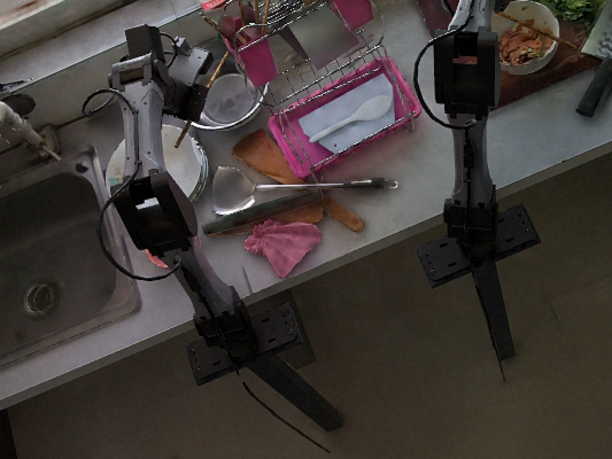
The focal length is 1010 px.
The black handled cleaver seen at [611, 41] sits 188 cm from the camera.
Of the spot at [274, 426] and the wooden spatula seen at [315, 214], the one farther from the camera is the spot at [274, 426].
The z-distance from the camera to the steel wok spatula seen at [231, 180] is 198 cm.
